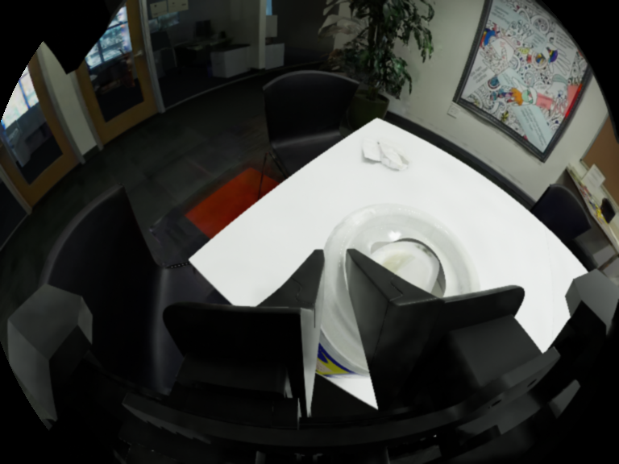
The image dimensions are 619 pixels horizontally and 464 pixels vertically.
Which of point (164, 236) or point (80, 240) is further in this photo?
point (164, 236)

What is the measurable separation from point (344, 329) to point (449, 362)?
6.3cm

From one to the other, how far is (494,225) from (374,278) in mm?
606

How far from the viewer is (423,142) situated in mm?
663

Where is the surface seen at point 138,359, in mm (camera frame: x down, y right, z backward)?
(309, -414, -374)

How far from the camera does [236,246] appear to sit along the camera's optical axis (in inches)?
14.34

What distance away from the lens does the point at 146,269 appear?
50.1cm

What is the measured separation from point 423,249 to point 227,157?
1.80 m

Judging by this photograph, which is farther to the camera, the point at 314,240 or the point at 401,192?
the point at 401,192

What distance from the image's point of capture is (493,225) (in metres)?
0.46

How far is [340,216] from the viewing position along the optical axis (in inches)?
16.67

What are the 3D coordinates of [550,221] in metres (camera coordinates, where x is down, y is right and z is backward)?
(-0.057, 1.369, -0.759)

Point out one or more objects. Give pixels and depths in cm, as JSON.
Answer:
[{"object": "chair", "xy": [301, 132], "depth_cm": 103.8}, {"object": "crumpled wipe", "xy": [384, 150], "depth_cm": 54.4}]

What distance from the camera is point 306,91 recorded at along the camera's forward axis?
89.2 cm

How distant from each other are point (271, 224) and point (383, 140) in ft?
1.41

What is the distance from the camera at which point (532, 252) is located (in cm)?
41.8

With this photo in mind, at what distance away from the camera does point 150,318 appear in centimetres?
48.0

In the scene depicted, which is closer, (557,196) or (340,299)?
(340,299)
